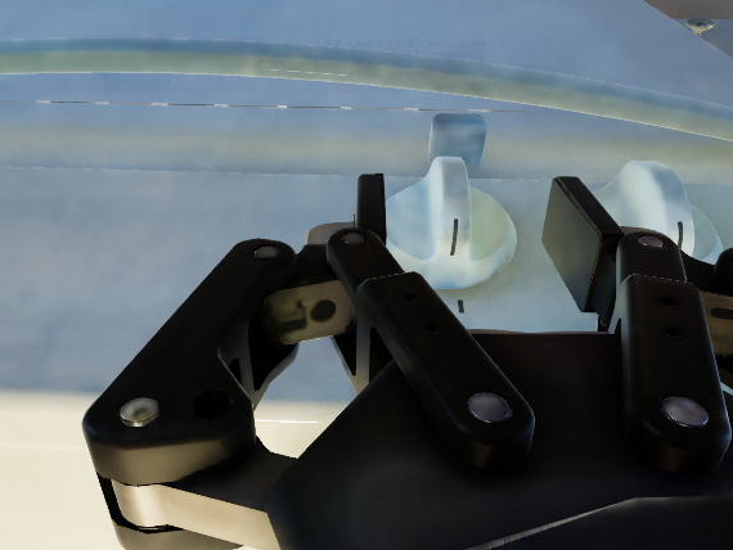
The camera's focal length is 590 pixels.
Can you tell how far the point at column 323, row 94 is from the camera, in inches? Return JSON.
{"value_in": 14.4}
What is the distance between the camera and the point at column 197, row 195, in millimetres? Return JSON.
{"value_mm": 251}
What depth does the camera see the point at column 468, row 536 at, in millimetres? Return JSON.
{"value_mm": 71}
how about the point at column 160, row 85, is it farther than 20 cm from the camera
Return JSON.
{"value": true}
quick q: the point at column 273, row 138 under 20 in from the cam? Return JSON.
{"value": true}
